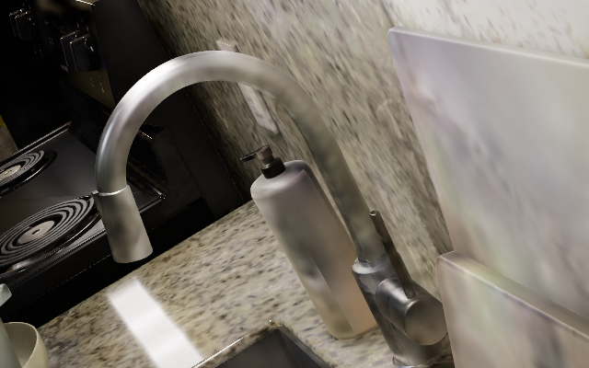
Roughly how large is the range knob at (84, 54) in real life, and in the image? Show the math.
True size ≈ 4.9 cm
Opposite edges: (80, 36), (89, 71)
Size in the image = √((89 - 80)² + (71 - 36)²) = 36 px
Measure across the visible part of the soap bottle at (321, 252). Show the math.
True size ≈ 21.6 cm
Opposite edges: (261, 147), (367, 332)
Size in the image = √((367 - 261)² + (332 - 147)²) = 213 px
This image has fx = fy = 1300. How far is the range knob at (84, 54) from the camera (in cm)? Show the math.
Depth = focal length × true size / size in the image = 1300 × 4.9 / 36 = 176.9 cm
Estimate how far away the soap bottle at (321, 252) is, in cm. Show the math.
Depth = focal length × true size / size in the image = 1300 × 21.6 / 213 = 131.8 cm
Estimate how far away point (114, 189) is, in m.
1.08
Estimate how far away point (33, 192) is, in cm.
216.1
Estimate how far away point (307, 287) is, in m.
1.30
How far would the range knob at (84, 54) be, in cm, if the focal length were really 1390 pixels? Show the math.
Depth = focal length × true size / size in the image = 1390 × 4.9 / 36 = 189.2 cm
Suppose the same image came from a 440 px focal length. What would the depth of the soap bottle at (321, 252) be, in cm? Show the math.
Depth = focal length × true size / size in the image = 440 × 21.6 / 213 = 44.6 cm
